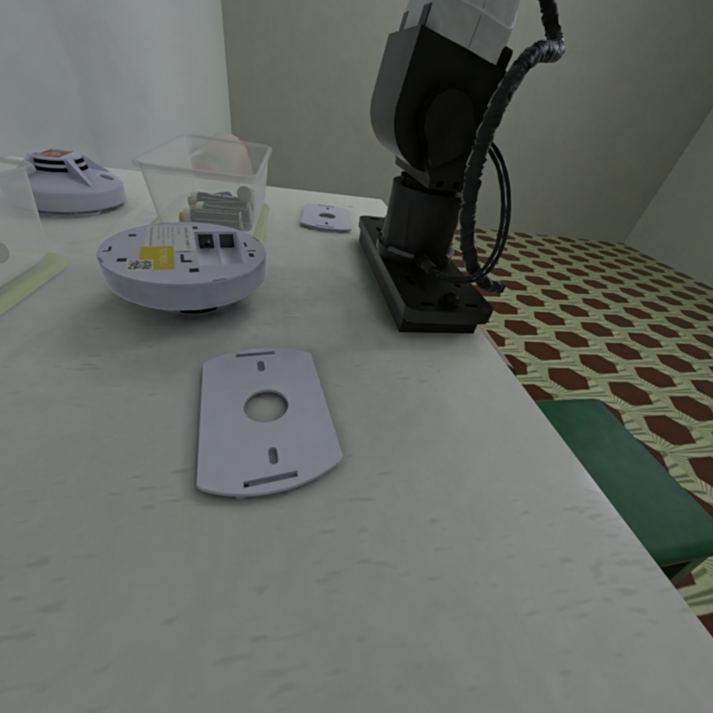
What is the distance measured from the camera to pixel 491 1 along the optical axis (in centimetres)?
17.4

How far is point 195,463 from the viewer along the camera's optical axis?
0.145 meters

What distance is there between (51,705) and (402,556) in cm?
10.6

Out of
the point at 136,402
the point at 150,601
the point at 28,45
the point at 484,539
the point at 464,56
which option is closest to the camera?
the point at 150,601

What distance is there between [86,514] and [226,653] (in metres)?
0.072

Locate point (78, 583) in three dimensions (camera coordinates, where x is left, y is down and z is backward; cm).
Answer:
(8.9, 7.3, -10.9)

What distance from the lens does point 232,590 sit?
113mm

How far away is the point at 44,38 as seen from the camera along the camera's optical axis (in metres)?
0.524

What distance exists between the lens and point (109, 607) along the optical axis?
0.347 feet

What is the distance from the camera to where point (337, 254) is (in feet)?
1.110

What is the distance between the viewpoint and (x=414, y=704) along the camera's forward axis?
0.098 metres

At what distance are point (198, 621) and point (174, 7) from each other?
1753 mm

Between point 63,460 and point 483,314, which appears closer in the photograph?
point 63,460

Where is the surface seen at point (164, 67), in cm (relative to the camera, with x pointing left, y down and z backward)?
(61.3, -92.9, -104.2)

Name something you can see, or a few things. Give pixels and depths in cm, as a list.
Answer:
- pale lavender smoke detector [217, 268]: 19.9 cm
- pale lavender base plate [223, 416]: 16.0 cm

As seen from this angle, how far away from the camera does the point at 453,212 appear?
0.252 metres

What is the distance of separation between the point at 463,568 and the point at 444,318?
0.493 ft

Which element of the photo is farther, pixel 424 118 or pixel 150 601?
pixel 424 118
